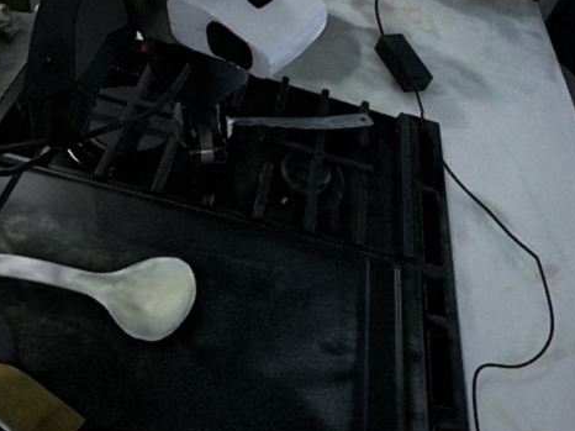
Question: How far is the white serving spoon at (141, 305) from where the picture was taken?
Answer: 449mm.

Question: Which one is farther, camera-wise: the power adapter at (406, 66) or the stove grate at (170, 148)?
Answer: The power adapter.

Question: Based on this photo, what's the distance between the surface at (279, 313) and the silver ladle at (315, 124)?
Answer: 271mm.

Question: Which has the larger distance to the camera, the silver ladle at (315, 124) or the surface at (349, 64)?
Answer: The surface at (349, 64).

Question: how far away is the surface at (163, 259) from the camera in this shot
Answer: 464mm.

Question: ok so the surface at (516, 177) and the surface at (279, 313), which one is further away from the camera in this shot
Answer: The surface at (516, 177).

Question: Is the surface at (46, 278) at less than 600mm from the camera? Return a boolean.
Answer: True

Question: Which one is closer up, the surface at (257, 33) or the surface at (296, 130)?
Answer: The surface at (257, 33).

